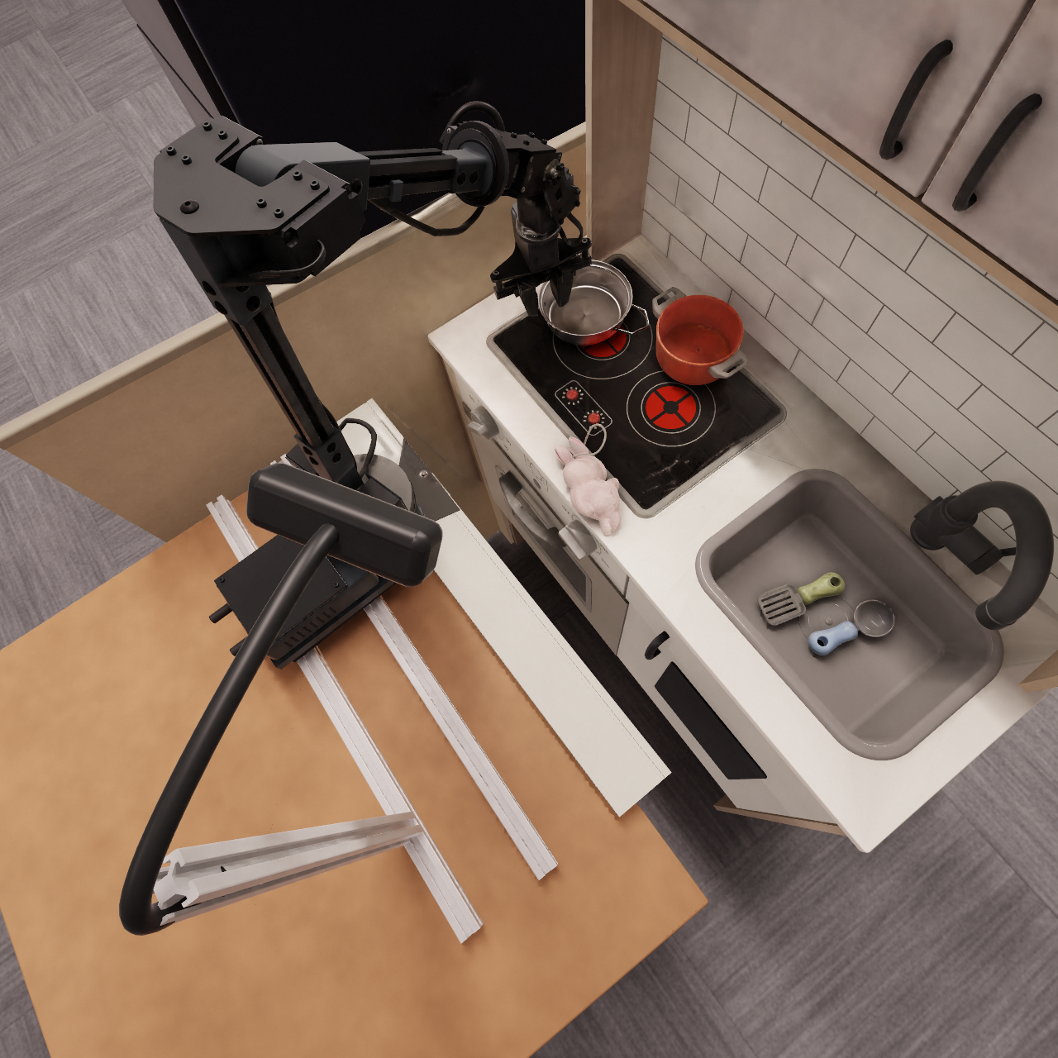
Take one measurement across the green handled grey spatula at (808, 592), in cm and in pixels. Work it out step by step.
True size ≈ 8.4 cm
Edge pixels: (762, 612), (842, 579)
Size in pixels = √((842 − 762)² + (612 − 579)²) = 87 px
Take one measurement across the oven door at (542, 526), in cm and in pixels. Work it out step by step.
True size ≈ 33.0 cm
Edge pixels: (473, 439), (623, 629)
Size in pixels = √((623 − 473)² + (629 − 439)²) = 242 px
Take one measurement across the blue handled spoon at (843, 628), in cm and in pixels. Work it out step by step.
True size ≈ 8.5 cm
Edge pixels: (808, 640), (892, 612)
Size in pixels = √((892 − 808)² + (640 − 612)²) = 89 px
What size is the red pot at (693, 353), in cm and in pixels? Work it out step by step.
True size ≈ 9.1 cm
Edge pixels: (697, 295), (704, 384)
Size in pixels = √((704 − 697)² + (384 − 295)²) = 89 px
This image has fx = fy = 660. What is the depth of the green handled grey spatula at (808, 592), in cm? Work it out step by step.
Distance = focal length × true size / size in pixels = 660 × 8.4 / 87 = 63.7 cm
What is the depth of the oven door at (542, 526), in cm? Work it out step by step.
Distance = focal length × true size / size in pixels = 660 × 33.0 / 242 = 90.0 cm
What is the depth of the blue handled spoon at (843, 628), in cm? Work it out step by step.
Distance = focal length × true size / size in pixels = 660 × 8.5 / 89 = 63.0 cm
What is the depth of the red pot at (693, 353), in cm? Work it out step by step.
Distance = focal length × true size / size in pixels = 660 × 9.1 / 89 = 67.5 cm
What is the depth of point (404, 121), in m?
0.896
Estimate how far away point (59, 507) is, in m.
1.437
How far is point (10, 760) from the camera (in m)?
0.648
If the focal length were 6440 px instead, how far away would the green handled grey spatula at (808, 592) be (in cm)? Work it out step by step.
Distance = focal length × true size / size in pixels = 6440 × 8.4 / 87 = 621.8 cm
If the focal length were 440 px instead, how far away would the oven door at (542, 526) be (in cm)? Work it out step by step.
Distance = focal length × true size / size in pixels = 440 × 33.0 / 242 = 60.0 cm
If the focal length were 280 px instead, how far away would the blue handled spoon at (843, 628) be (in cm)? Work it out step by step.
Distance = focal length × true size / size in pixels = 280 × 8.5 / 89 = 26.7 cm
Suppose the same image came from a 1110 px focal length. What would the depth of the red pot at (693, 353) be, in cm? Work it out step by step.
Distance = focal length × true size / size in pixels = 1110 × 9.1 / 89 = 113.5 cm
